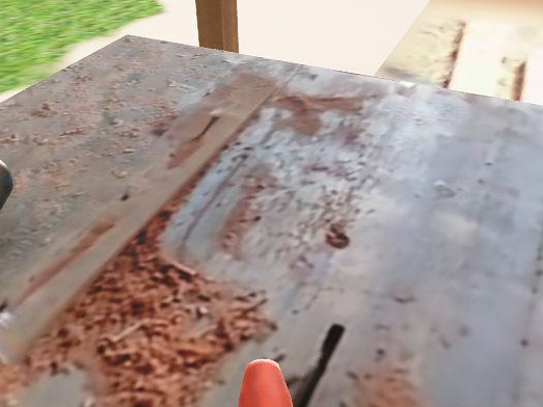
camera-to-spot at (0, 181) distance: 1.1 ft
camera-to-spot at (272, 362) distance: 0.8 ft
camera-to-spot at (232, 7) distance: 5.0 ft
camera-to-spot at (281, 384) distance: 0.7 ft
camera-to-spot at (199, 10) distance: 4.9 ft
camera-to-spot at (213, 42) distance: 5.1 ft
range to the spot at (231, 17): 5.0 ft
